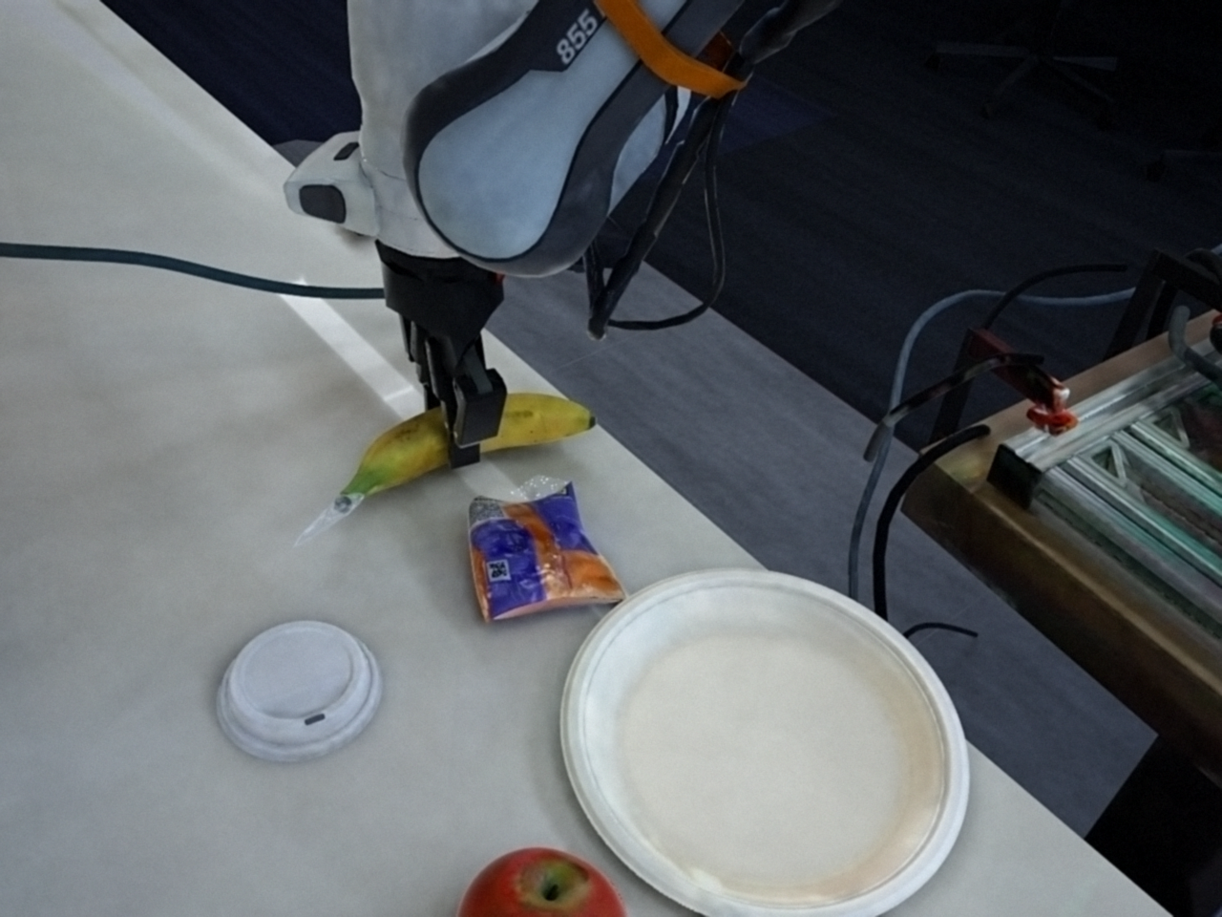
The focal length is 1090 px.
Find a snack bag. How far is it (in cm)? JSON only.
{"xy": [537, 570], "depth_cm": 65.8}
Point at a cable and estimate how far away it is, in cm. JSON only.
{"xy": [917, 326], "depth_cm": 108.3}
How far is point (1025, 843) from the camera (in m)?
0.585
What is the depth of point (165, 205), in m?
1.002
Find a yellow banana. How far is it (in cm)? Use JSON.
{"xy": [424, 445], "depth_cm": 73.1}
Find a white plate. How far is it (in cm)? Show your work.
Pixel: (751, 718)
Edges: (561, 742), (965, 742)
Apparent size = 965 − 561 = 404 px
True size ≈ 22.5 cm
Depth = focal length × true size ÷ apparent size = 1090 × 22.5 ÷ 404 = 60.7 cm
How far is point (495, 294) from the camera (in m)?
0.666
